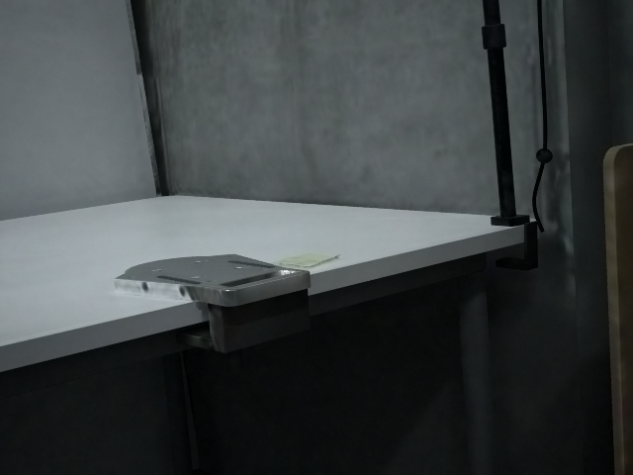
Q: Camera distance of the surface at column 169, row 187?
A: Somewhere near 256 centimetres.
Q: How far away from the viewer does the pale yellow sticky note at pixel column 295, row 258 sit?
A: The depth is 142 centimetres.
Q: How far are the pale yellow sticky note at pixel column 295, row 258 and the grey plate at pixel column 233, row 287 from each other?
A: 27 centimetres
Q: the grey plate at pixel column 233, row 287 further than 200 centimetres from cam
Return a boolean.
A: false
